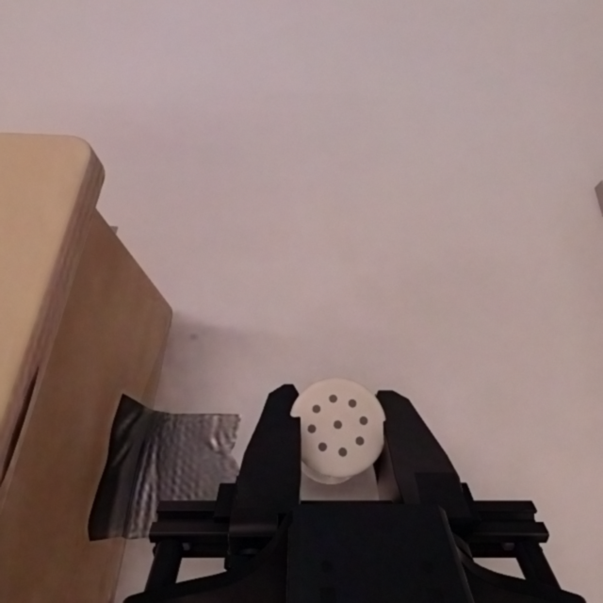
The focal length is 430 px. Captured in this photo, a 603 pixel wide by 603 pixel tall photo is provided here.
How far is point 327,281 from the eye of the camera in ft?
0.710

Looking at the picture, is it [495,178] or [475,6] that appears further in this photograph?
[475,6]

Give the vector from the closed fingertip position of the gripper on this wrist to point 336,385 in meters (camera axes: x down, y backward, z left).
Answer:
(-0.013, 0.016, 0.000)

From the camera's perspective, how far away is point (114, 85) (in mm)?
274

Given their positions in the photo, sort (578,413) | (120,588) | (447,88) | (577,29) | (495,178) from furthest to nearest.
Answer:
(577,29) > (447,88) > (495,178) > (578,413) > (120,588)

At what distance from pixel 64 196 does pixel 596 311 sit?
226mm

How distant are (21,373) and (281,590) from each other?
0.231 ft

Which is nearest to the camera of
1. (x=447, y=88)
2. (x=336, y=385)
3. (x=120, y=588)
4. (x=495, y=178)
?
(x=336, y=385)

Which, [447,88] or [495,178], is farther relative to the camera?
[447,88]

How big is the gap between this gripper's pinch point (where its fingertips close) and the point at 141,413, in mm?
80

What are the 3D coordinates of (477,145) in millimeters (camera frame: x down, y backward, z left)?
(-90, -250, -101)

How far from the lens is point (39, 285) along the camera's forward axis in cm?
10.0

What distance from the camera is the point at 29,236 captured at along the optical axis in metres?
0.106

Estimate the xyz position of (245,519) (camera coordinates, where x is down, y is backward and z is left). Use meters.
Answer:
(0.051, -0.102, 0.013)

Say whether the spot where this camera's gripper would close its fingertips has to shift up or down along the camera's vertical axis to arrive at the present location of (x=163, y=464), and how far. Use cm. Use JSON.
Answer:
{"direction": "down", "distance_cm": 2.9}

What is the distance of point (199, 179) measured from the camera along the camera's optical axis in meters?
0.243

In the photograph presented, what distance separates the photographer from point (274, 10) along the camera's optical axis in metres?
0.302

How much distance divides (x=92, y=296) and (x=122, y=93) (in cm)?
19.3

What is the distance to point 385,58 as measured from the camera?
0.920ft

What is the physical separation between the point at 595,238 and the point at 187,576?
0.246m

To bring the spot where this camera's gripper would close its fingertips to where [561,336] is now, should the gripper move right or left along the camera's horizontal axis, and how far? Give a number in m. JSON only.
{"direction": "right", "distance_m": 0.110}

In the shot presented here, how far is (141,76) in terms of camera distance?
10.91 inches

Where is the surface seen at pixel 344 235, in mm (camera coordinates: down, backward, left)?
(-35, -227, -22)

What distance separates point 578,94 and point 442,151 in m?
0.099

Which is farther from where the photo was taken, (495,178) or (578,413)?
(495,178)

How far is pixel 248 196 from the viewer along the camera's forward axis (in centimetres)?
23.8

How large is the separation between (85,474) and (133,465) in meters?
0.035
